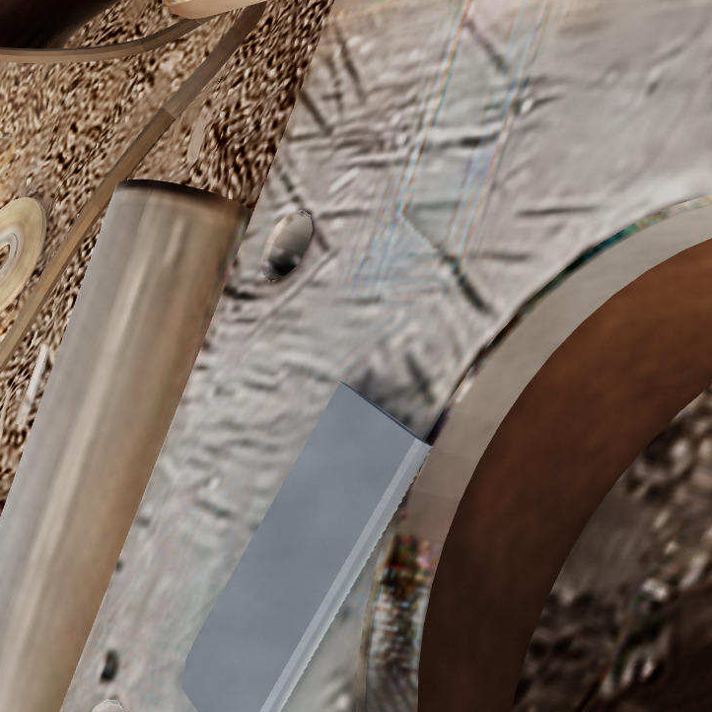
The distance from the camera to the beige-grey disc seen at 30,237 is 25.1 inches.
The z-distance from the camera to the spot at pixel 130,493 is 15.9 inches.
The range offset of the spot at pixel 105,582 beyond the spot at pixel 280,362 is 3.9 inches.
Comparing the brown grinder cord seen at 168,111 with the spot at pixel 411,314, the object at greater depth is the brown grinder cord seen at 168,111.
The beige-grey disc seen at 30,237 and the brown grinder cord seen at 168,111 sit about 7.1 inches from each other.
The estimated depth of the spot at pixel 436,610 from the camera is 10.9 inches.
